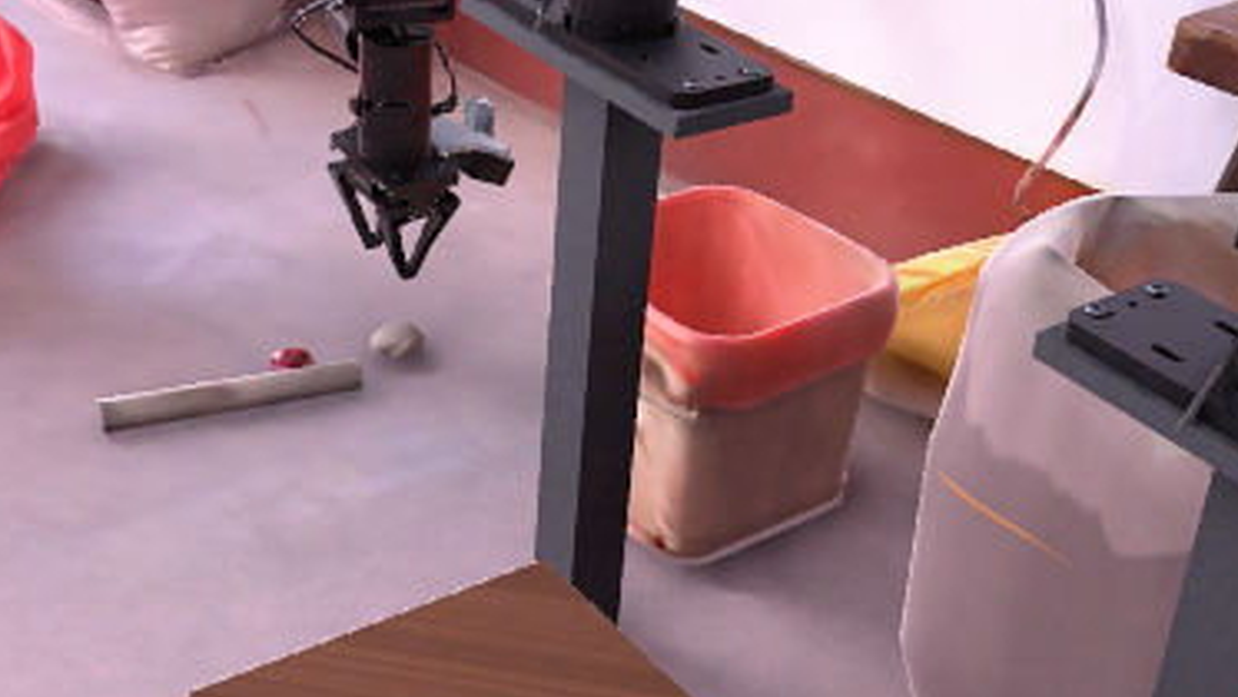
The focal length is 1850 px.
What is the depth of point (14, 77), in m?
1.811
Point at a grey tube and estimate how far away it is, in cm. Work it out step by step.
Pixel: (170, 409)
Endpoints: (99, 417), (361, 373)
Apparent span = √((361 - 99)² + (417 - 373)²) = 266 px
Physical span ≈ 20.3 cm
Distance from the camera = focal length × physical span / apparent span = 1850 × 20.3 / 266 = 141.2 cm
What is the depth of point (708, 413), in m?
1.243
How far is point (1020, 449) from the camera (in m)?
0.936
